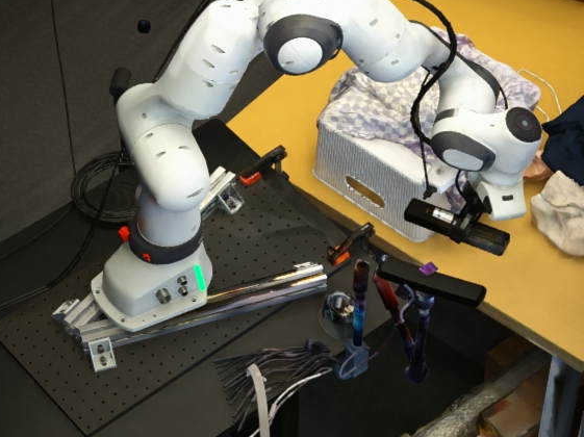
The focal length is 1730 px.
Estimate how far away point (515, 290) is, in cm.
330.7
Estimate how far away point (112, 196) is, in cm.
335.6
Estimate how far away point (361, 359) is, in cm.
311.5
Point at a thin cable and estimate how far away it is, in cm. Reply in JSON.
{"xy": [271, 414], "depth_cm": 298.2}
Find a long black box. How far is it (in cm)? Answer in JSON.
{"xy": [414, 213], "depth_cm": 318.7}
